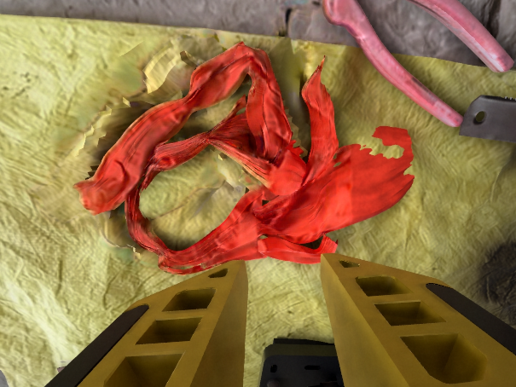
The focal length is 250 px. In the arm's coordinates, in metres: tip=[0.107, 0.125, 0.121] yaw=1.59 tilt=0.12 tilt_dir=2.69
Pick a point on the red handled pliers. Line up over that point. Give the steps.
Red handled pliers: pixel (342, 15)
Going straight down, the gripper lands at: (270, 189)
Gap right in the picture: about 0.055 m
Gap up in the picture: about 0.105 m
Picture right, in the arm's axes = (cos(yaw), sin(yaw)) = (cos(1.59), sin(1.59)) = (-0.019, 1.000)
Picture up, in the arm's axes = (-sin(yaw), cos(yaw)) = (-1.000, -0.019)
Move = gap right * picture right + gap up * picture up = 0.055 * (-0.019, 1.000) + 0.105 * (-1.000, -0.019) = (-0.106, 0.053) m
New position = tip + move = (0.107, 0.125) + (-0.106, 0.053) = (0.001, 0.178) m
Distance to move = sqrt((-0.106)^2 + 0.053^2) = 0.119 m
Lined up before moving (within 0.02 m)? 0.119 >= 0.02, so no
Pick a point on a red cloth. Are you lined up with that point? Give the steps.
Red cloth: pixel (306, 217)
Going straight down, the gripper lands at: (270, 189)
Gap right in the picture: about 0.026 m
Gap up in the picture: about -0.024 m
Picture right, in the arm's axes = (cos(yaw), sin(yaw)) = (cos(1.59), sin(1.59)) = (-0.019, 1.000)
Picture up, in the arm's axes = (-sin(yaw), cos(yaw)) = (-1.000, -0.019)
Move = gap right * picture right + gap up * picture up = 0.026 * (-0.019, 1.000) + (-0.024) * (-1.000, -0.019) = (0.024, 0.026) m
New position = tip + move = (0.107, 0.125) + (0.024, 0.026) = (0.131, 0.151) m
Distance to move = sqrt(0.024^2 + 0.026^2) = 0.035 m
Lined up (within 0.02 m)? 0.035 >= 0.02, so no
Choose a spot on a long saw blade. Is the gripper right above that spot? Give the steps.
Long saw blade: pixel (506, 122)
Going straight down, the gripper lands at: (270, 189)
Gap right in the picture: about 0.179 m
Gap up in the picture: about 0.030 m
Picture right, in the arm's axes = (cos(yaw), sin(yaw)) = (cos(1.59), sin(1.59)) = (-0.019, 1.000)
Picture up, in the arm's axes = (-sin(yaw), cos(yaw)) = (-1.000, -0.019)
Move = gap right * picture right + gap up * picture up = 0.179 * (-0.019, 1.000) + 0.030 * (-1.000, -0.019) = (-0.033, 0.178) m
New position = tip + move = (0.107, 0.125) + (-0.033, 0.178) = (0.074, 0.303) m
Distance to move = sqrt((-0.033)^2 + 0.178^2) = 0.181 m
Lined up (within 0.02 m)? 0.181 >= 0.02, so no
